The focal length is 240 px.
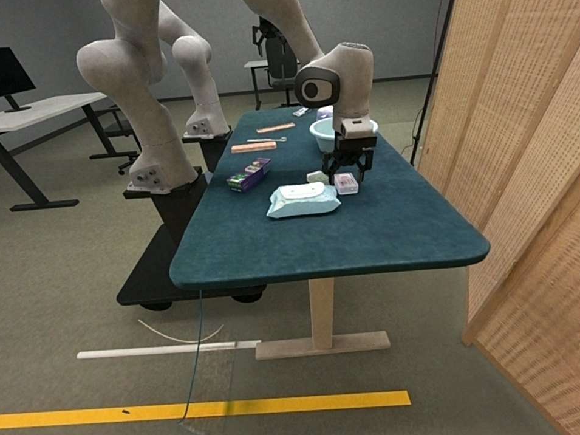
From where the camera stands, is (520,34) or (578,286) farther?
(520,34)

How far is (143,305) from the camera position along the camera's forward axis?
4.226ft

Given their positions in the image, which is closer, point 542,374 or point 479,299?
point 542,374

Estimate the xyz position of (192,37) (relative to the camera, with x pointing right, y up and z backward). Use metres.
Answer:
(-0.385, 0.709, -0.991)

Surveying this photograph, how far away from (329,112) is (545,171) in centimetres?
82.5

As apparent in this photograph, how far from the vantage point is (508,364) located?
0.864 meters

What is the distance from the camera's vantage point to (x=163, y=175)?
0.763 m

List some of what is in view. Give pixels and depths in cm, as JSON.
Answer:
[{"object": "pink toothbrush case", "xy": [259, 146], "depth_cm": 104.2}, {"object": "light blue wet wipes pack", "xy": [299, 195], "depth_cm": 62.5}, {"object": "clear floss pick box", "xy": [342, 181], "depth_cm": 72.1}, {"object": "purple toothpaste box", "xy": [240, 178], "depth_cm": 75.9}, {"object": "black light stand", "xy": [449, 9], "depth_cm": 128.7}]

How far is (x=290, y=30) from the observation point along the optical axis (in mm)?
593

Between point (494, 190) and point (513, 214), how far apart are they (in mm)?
332

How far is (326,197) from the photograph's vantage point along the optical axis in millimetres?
619

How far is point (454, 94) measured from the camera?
1521 mm

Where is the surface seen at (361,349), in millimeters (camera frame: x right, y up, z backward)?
(312, -580, -1049)

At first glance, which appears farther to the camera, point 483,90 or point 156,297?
point 483,90

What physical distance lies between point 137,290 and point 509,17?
213.7 cm

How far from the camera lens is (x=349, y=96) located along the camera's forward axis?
0.550m

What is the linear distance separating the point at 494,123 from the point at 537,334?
954mm

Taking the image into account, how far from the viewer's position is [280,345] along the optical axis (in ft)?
3.565
